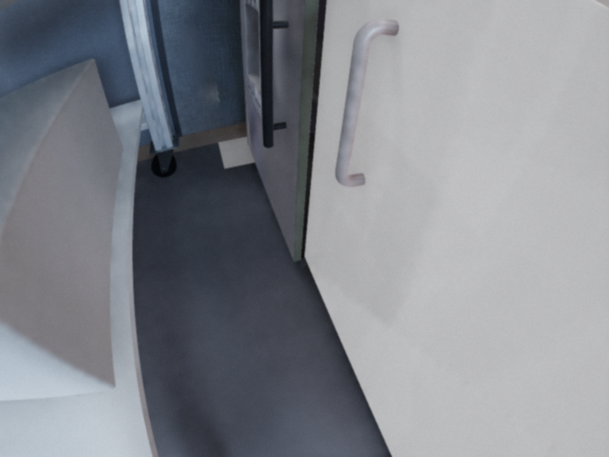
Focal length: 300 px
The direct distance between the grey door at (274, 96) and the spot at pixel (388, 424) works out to 411 mm.
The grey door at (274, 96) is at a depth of 348 mm.
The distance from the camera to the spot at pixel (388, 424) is 283 mm.
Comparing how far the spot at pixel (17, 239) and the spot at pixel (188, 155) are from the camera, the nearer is the spot at pixel (17, 239).
